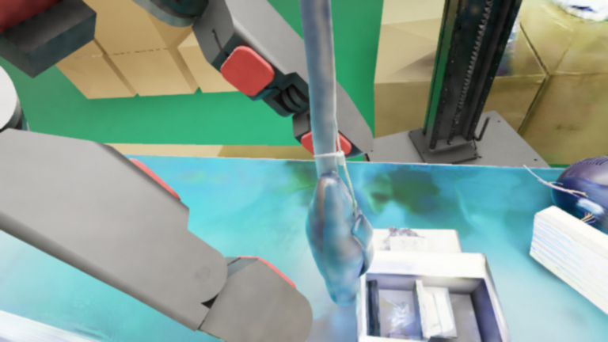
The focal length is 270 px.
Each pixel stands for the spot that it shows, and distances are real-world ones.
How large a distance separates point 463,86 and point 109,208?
86.0cm

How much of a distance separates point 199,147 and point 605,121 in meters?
1.77

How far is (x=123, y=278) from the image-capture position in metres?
0.09

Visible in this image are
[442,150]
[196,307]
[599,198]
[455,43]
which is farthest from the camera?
[442,150]

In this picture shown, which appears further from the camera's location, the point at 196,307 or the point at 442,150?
the point at 442,150

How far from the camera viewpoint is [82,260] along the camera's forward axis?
0.09m

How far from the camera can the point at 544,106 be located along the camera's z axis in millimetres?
1091

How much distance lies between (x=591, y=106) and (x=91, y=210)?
1541 millimetres

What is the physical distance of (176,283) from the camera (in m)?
0.10

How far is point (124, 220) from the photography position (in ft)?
0.32

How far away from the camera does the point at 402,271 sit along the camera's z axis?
28.3 centimetres

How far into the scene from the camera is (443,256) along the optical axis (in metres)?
0.28

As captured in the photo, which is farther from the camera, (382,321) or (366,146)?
(382,321)

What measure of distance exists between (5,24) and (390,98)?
1.25m

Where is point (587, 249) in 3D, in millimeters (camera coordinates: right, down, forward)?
(313, 87, 300)

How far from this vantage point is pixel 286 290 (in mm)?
133

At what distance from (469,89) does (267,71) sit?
2.702ft

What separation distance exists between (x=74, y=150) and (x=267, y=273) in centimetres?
8.9

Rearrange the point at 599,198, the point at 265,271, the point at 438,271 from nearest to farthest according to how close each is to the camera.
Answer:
1. the point at 265,271
2. the point at 438,271
3. the point at 599,198

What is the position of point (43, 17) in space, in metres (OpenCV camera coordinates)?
(-0.122, -0.072, 0.128)

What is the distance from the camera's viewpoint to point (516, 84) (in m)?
1.05

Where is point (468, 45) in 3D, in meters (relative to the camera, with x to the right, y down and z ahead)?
(0.414, -0.316, 0.687)

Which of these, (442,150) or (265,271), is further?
(442,150)
